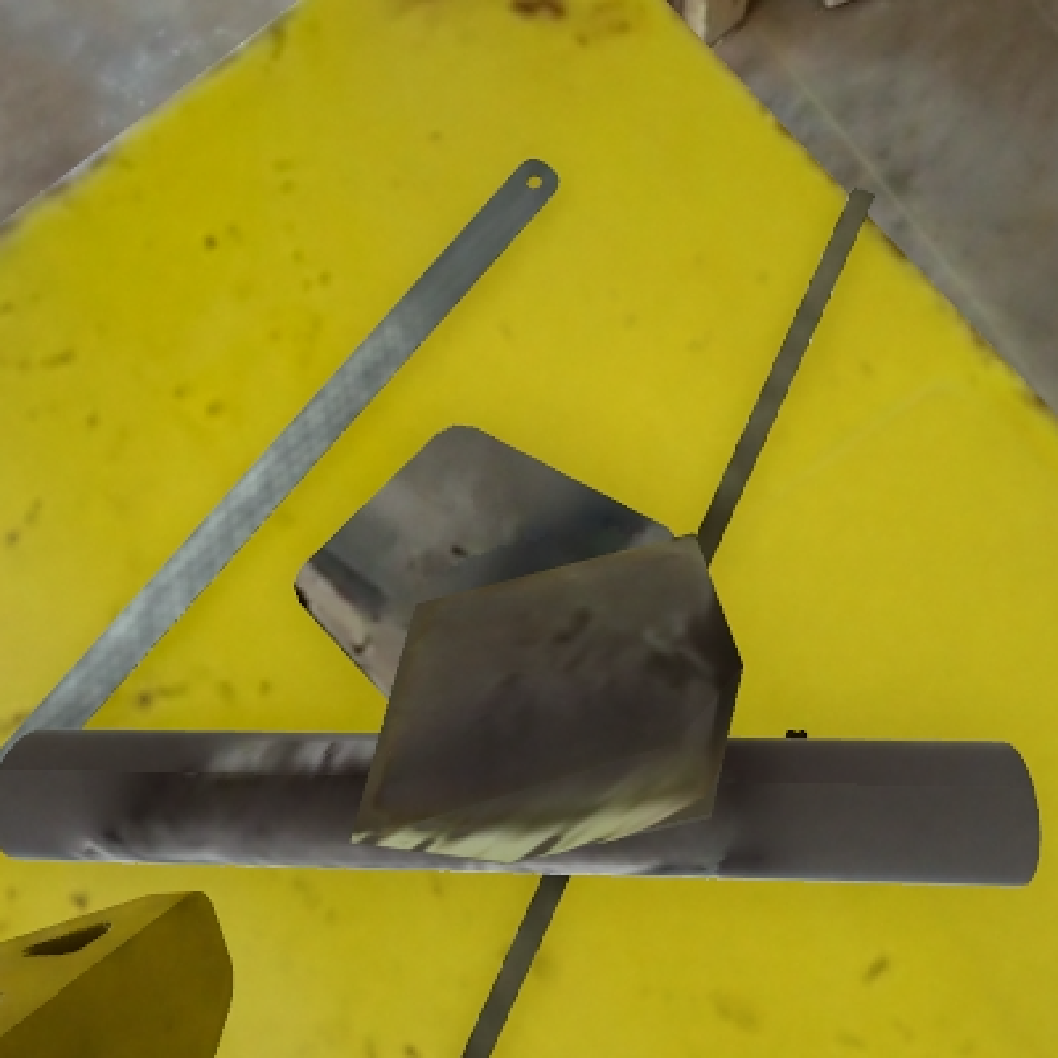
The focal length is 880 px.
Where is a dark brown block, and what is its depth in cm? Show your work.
Position in the image: (588, 651)
Edges: (373, 759), (742, 664)
Apparent size = sqrt((742 - 373)^2 + (759 - 664)^2) = 381 px
Physical size: about 7.3 cm
Distance from the camera = focal length * physical size / apparent size = 880 * 7.3 / 381 = 16.9 cm
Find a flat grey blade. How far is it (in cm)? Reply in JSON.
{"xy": [88, 675], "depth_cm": 22.7}
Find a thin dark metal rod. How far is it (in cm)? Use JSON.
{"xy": [765, 406], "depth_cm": 22.4}
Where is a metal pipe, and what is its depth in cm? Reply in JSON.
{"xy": [175, 815], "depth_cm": 19.1}
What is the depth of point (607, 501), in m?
0.205
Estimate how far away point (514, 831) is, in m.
0.168
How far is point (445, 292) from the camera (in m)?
0.236
